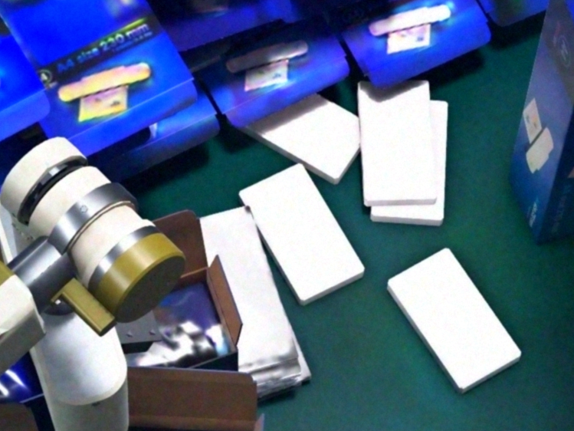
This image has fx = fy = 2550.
Along the camera's depth axis, how much farther is the surface at x=398, y=170 than the surface at x=120, y=424? [meters] A rough figure will do. Return JSON. -> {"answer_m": 0.7}
Estimate the camera's range to the surface at x=497, y=103. [meters] A rough figure will do. Return JSON. -> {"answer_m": 2.3}
Find the distance between the surface at x=30, y=114 and the surface at x=408, y=370. [meters] A rough figure will do. Return JSON. -> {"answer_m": 0.5}
distance camera the surface at x=30, y=114
[meters] A rough figure will do. Return JSON. -> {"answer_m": 1.9}
Ranking the surface at x=408, y=370 and the surface at x=31, y=395 by distance from the camera, which comes out farther? Return JSON. -> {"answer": "surface at x=408, y=370"}
